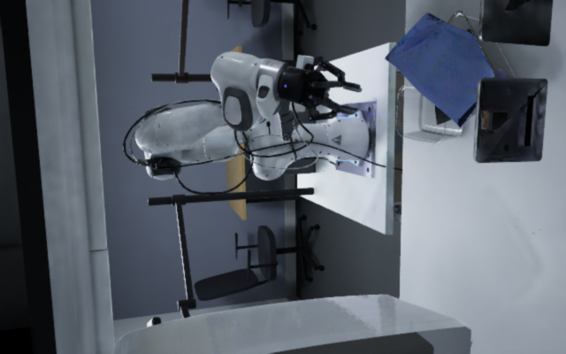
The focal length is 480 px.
<question>Guess how far the surface at (537, 309) is from the lens. I need it in cm. Answer in JSON.</question>
<answer>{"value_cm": 75.0}</answer>
<question>Distance of the surface at (533, 99) from the lens? I need it in cm. Answer in JSON.</question>
<answer>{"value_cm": 51.3}</answer>
<question>How far away from the viewer does the surface at (500, 208) sit? I need it in cm. Answer in JSON.</question>
<answer>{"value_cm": 81.5}</answer>
